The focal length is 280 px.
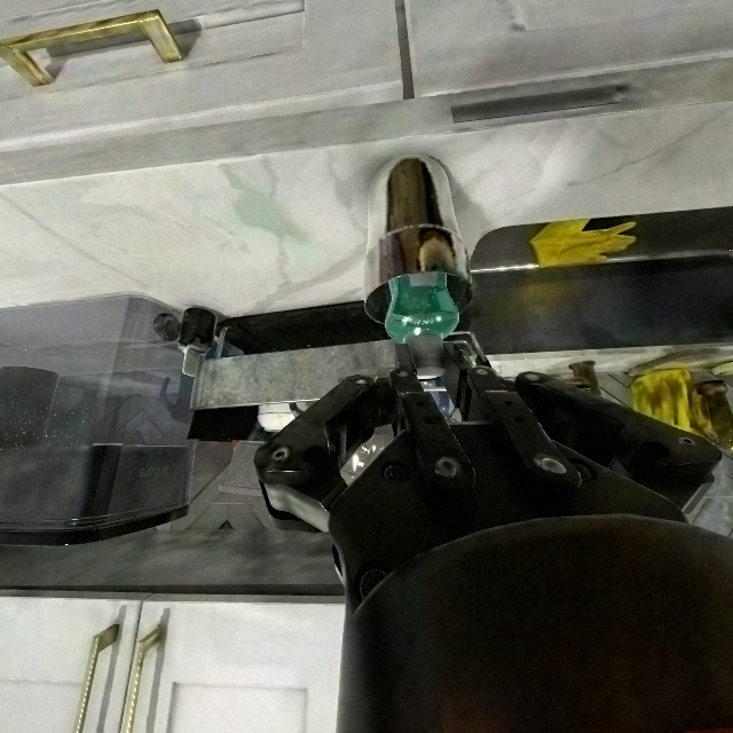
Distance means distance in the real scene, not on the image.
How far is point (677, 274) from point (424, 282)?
83.8cm

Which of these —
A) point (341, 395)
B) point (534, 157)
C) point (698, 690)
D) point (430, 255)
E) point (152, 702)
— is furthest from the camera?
point (152, 702)

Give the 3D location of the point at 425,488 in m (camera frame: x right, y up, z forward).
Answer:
(0.015, -0.031, 0.072)

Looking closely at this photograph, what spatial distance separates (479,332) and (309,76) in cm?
55.2

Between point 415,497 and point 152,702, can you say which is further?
point 152,702

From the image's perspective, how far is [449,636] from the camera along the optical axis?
0.031m

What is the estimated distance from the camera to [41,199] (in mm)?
210

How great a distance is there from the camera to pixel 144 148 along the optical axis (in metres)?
0.195

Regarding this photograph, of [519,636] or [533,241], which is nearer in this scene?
[519,636]

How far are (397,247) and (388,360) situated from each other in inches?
6.43

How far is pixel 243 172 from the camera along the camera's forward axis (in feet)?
0.634

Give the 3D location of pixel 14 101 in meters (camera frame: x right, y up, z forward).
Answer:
(-0.303, 0.228, 0.240)

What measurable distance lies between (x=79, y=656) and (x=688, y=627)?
2.105ft

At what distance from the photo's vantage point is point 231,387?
13.38 inches

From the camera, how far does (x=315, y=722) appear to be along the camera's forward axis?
0.324m

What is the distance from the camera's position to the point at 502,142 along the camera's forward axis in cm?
17.9

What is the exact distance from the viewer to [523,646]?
0.028 m
